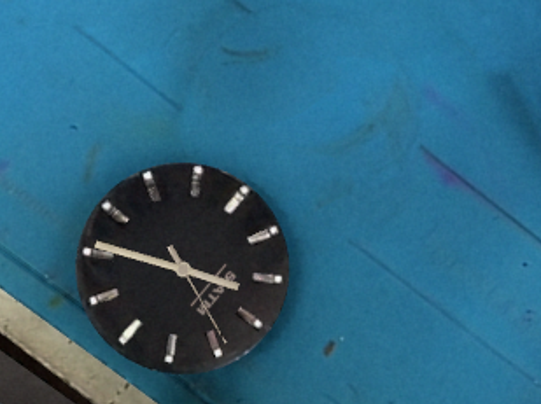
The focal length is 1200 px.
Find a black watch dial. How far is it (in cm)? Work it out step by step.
Position in the image: (184, 289)
Edges: (75, 268), (288, 268)
Span in pixels = 288 - 75 = 213 px
True span ≈ 3.4 cm
Depth = focal length · true span / span in pixels = 1200 · 3.4 / 213 = 19.2 cm
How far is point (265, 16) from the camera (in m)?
0.193
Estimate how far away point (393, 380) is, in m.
0.199
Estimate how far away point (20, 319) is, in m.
0.196
